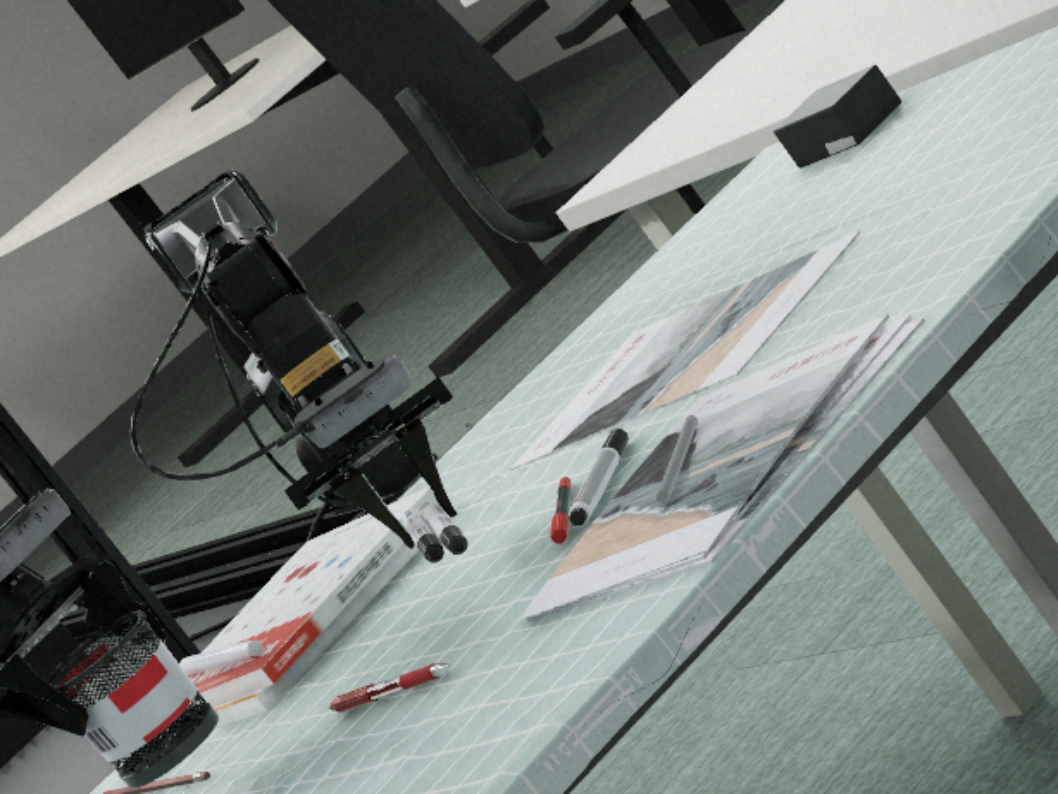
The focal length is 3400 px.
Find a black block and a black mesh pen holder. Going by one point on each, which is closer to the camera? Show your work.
Black block: at (841, 128), depth ~ 300.1 cm
Black mesh pen holder: at (130, 696), depth ~ 242.7 cm
Compare the depths: 242.7 < 300.1
Answer: black mesh pen holder
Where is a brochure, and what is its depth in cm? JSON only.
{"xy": [665, 379], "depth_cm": 271.7}
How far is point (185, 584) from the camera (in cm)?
343.4
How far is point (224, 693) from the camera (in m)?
2.683
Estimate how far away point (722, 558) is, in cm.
222.6
